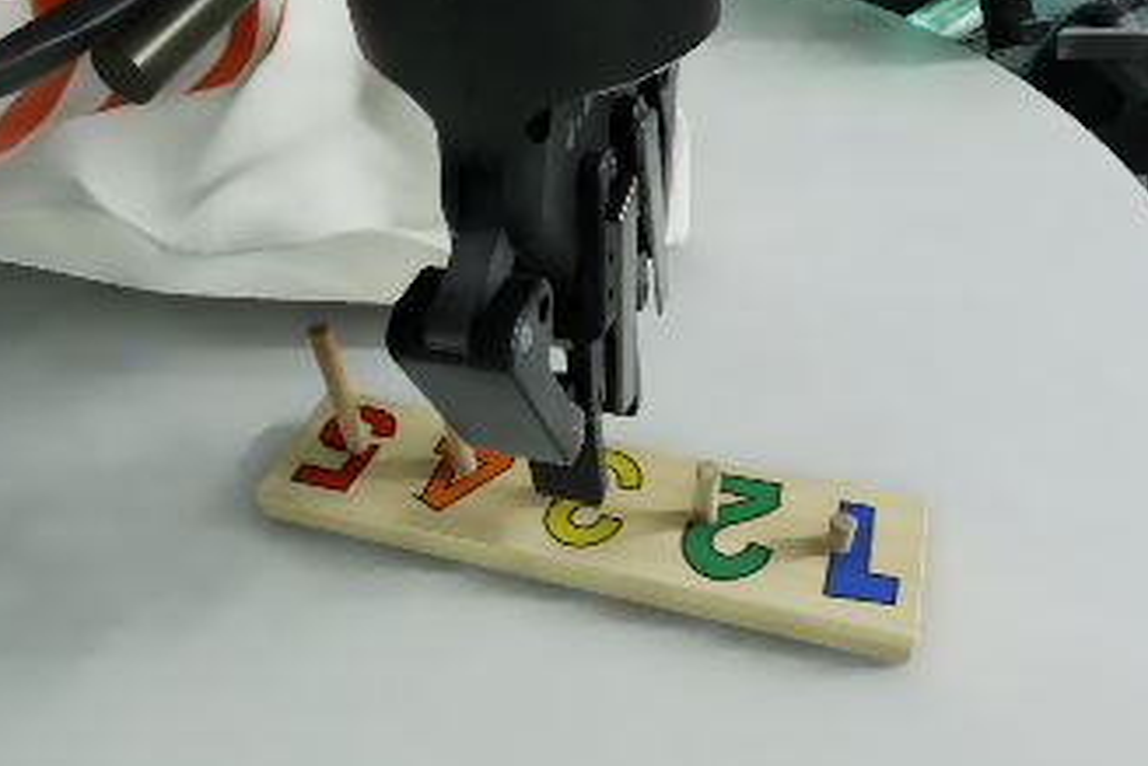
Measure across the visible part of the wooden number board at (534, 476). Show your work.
Real span: about 21.2 cm
Endpoints: (304, 423), (923, 568)
Span in the image = sqrt((923 - 304)^2 + (568 - 423)^2) = 636 px
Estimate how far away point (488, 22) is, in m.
0.15
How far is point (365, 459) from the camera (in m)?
0.30
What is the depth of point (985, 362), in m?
0.34
